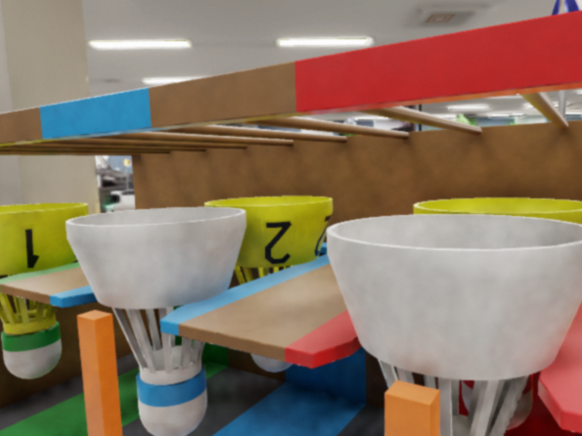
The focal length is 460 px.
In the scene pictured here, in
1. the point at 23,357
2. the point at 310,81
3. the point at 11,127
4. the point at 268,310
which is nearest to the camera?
the point at 310,81

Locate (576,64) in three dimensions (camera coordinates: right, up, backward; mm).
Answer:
(49, 26, -77)

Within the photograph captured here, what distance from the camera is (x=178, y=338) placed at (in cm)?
36.8

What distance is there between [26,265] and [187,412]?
0.11 m

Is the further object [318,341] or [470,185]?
[470,185]

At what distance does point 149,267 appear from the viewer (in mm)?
152

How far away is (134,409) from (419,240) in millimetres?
224

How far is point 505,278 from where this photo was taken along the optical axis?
86 millimetres

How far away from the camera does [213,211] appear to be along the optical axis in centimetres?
20.7

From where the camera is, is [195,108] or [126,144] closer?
[195,108]

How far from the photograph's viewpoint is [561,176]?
20.6 cm

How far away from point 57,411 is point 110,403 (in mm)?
163

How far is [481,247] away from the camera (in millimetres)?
143

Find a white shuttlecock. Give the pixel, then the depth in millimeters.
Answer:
(139,253), 149 millimeters

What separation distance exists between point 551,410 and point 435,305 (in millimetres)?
31

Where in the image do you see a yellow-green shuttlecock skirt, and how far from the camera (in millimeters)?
[1, 253], 218 millimeters

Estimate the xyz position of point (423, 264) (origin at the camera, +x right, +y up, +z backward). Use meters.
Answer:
(0.026, -0.009, -0.090)

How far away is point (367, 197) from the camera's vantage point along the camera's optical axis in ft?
0.86

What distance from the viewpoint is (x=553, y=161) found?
0.681 feet
